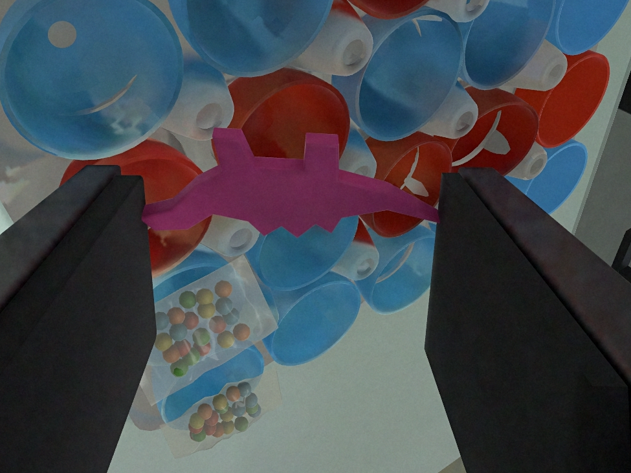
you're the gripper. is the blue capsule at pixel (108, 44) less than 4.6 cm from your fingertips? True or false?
False
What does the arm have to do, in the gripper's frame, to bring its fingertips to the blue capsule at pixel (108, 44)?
3.3 cm to the left, 2.1 cm up, 4.6 cm forward
